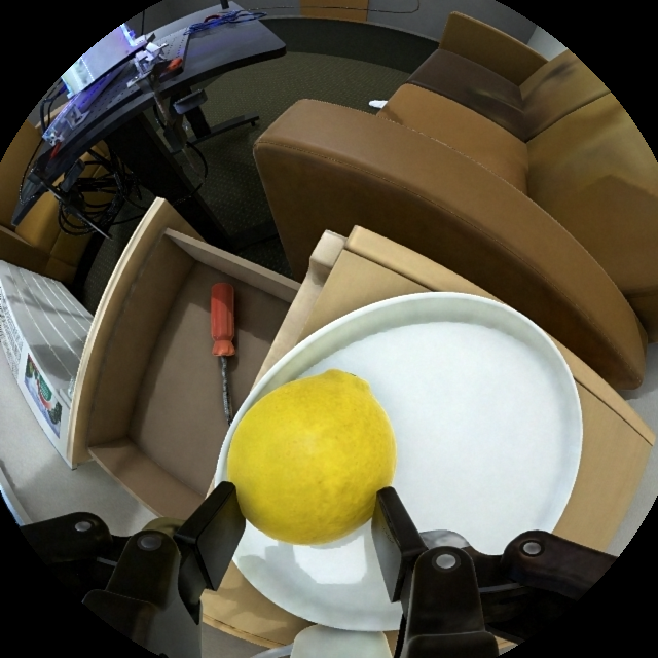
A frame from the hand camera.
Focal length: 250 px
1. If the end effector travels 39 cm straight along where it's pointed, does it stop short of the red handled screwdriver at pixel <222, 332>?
no
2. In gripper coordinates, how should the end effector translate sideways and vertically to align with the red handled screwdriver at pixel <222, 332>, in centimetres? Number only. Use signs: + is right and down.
(-12.3, -8.7)
